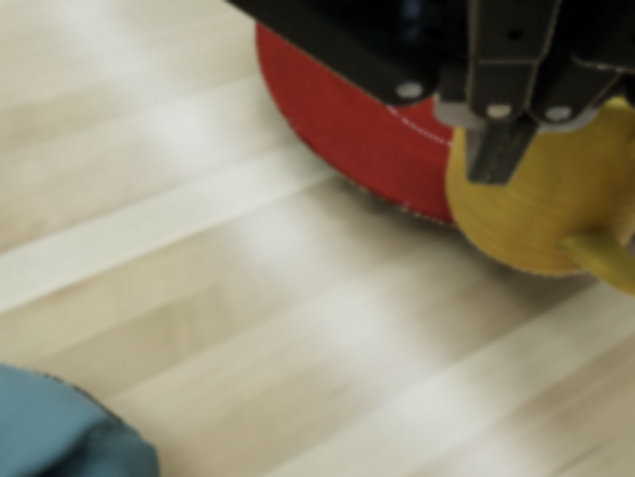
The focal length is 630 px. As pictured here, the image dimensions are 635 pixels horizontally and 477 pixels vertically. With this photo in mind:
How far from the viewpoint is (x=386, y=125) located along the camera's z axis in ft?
1.004

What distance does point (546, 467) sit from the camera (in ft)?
0.766

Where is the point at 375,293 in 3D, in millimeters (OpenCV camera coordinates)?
(26, 23, 272)

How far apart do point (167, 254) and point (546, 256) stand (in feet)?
0.521

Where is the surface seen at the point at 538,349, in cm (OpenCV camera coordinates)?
(9.3, 4.6, 25.7)

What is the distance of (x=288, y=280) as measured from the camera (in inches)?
10.86

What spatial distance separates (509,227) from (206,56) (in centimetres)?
20.1

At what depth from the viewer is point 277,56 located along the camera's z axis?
31.3cm

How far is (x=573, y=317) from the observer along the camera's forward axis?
26.3 cm

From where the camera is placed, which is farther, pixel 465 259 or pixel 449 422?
pixel 465 259

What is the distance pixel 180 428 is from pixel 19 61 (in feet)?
0.703

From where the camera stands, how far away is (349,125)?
293 mm

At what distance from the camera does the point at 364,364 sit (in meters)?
0.256

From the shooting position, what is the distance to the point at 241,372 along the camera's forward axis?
0.256 metres

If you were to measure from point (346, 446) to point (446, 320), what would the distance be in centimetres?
6.5

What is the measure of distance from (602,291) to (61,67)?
0.290 m

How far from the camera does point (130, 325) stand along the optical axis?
267mm

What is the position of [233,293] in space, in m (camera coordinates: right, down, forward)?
(-0.033, 0.022, 0.273)

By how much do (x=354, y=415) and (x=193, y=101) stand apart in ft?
0.583
